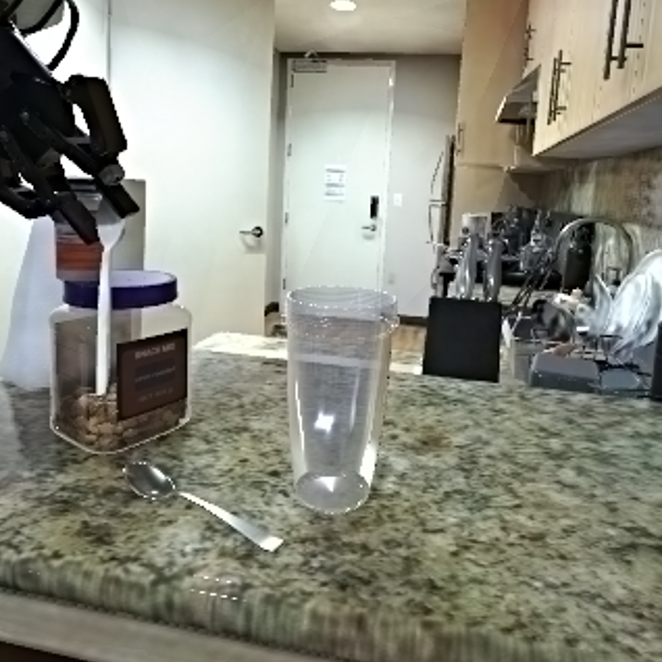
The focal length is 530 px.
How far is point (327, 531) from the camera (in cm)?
44.0
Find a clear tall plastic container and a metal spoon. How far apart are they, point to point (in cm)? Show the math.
Clear tall plastic container: at (342, 390), depth ≈ 43.3 cm
Metal spoon: at (153, 488), depth ≈ 48.2 cm
Gap across the image ≈ 20.3 cm
Depth gap = 48.2 - 43.3 = 4.9 cm
Straight-line distance = √(gap across the image² + depth gap²) = √(20.3² + 4.9²) = 20.9 cm
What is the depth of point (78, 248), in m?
0.536
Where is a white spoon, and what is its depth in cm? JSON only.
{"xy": [107, 227], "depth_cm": 43.6}
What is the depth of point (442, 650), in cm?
34.2
